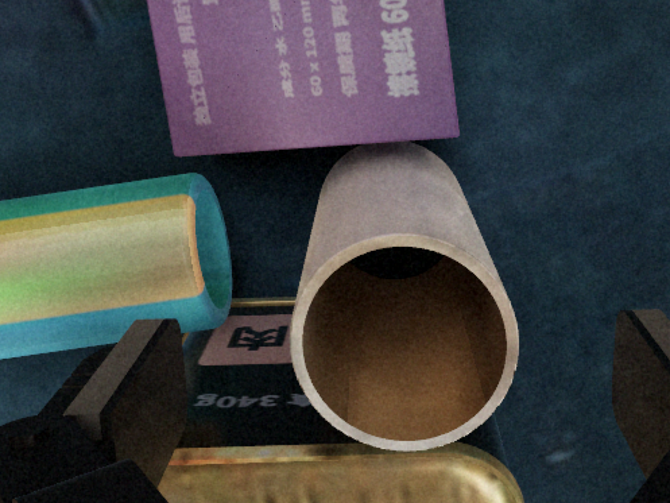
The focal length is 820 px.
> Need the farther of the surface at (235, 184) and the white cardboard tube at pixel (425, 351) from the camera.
From the camera's viewpoint, the farther of the surface at (235, 184) and the white cardboard tube at pixel (425, 351) is the surface at (235, 184).
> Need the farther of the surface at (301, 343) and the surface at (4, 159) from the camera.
From the camera's viewpoint, the farther of the surface at (301, 343) and the surface at (4, 159) is the surface at (4, 159).
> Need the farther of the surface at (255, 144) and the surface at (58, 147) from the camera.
From the camera's viewpoint, the farther of the surface at (255, 144) and the surface at (58, 147) is the surface at (58, 147).
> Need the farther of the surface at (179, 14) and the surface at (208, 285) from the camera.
From the camera's viewpoint, the farther of the surface at (179, 14) and the surface at (208, 285) is the surface at (208, 285).
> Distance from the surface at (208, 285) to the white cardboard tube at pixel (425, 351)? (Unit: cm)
The actual distance between the white cardboard tube at pixel (425, 351) and the surface at (208, 285) is close to 7.6 cm.
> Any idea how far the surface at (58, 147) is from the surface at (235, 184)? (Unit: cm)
distance from the surface at (58, 147) to the surface at (235, 184) is roughly 5.3 cm
